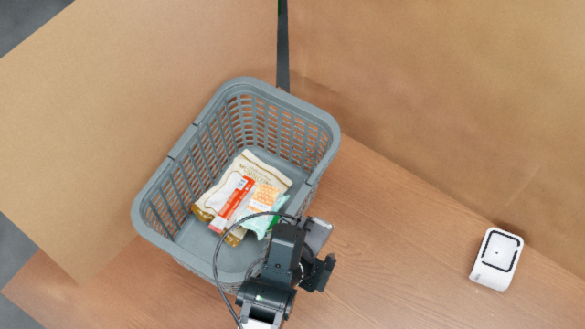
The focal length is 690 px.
Prompt: Estimate how far from the lens the white barcode scanner seen at 492,266 is. Answer in metres. Digits only.
Response: 1.54

Prompt: Which has the larger depth value, the grey plastic basket seen at 194,250 or the point at 131,135?
Response: grey plastic basket seen at 194,250

Prompt: How far back from the lens is the red packet seen at 241,186 in metres? Digits only.
Response: 1.64

Prompt: In this picture, how far from the camera is the point at 191,282 in metres? Digits only.
Response: 1.59

